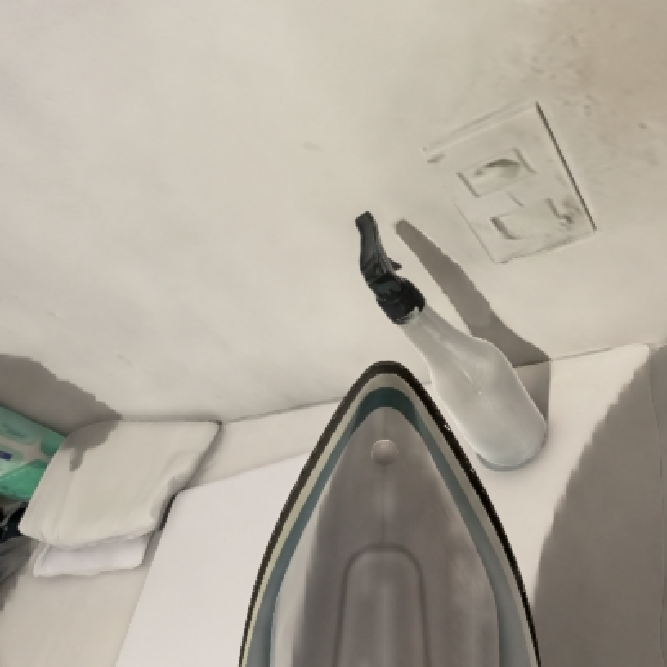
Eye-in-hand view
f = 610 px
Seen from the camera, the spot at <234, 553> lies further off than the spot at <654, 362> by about 0.178 m.
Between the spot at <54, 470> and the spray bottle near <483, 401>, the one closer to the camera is the spray bottle near <483, 401>.
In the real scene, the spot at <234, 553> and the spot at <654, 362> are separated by 0.477 m, point to point.
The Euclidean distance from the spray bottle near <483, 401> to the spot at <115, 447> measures 0.622 m.
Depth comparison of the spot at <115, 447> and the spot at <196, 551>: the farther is the spot at <115, 447>.
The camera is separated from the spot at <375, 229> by 0.444 m.
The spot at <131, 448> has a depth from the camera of 0.895 m.
